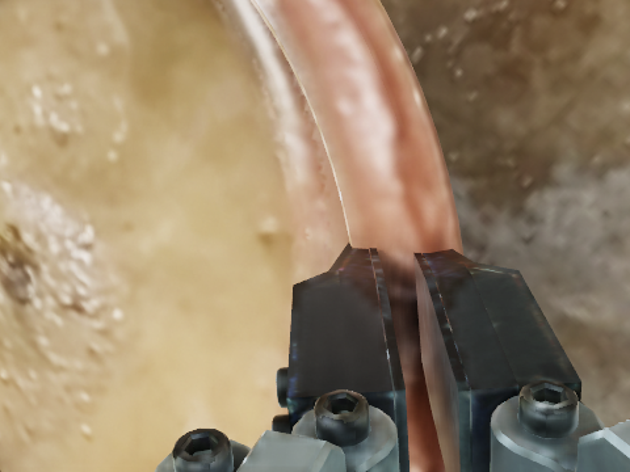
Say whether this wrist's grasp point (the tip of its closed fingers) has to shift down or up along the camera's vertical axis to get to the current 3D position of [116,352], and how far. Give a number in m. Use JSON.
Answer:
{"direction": "down", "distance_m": 0.030}

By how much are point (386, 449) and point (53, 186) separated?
0.16m

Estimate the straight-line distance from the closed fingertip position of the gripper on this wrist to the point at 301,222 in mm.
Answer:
31

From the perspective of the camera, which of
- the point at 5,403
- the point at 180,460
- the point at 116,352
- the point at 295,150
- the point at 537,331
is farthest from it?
the point at 5,403

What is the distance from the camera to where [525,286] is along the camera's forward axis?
0.10 m

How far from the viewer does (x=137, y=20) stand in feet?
0.60

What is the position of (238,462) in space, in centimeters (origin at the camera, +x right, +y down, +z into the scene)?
(-0.7, 2.0, 6.8)

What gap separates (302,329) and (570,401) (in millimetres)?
34

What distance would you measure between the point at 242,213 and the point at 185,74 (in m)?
0.04

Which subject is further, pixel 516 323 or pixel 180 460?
pixel 516 323

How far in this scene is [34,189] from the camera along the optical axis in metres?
0.20

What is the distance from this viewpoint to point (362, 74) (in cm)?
11.5

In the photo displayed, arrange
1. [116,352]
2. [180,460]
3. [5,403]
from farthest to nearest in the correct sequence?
[5,403], [116,352], [180,460]

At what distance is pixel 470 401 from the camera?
0.08 meters

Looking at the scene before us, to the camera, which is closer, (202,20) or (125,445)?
(202,20)

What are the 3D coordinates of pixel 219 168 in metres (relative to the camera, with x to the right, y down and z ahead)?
(-0.022, -0.016, 0.174)

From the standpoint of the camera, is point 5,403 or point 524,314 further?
point 5,403

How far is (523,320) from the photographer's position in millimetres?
89

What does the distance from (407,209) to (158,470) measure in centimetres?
6.0

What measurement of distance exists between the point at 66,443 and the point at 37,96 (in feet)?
0.32

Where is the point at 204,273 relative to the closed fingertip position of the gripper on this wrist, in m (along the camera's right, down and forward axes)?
(-0.039, 0.008, 0.041)

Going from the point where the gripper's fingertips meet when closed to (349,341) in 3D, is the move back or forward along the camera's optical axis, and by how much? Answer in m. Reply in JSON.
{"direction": "back", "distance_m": 0.050}

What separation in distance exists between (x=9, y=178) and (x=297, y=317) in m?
0.15

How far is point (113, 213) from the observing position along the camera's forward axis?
0.619 ft

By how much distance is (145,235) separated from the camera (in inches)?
7.28

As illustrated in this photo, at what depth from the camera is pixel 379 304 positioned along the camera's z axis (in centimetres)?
9.7

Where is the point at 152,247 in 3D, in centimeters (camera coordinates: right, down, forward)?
(-4.0, 0.3, 18.4)
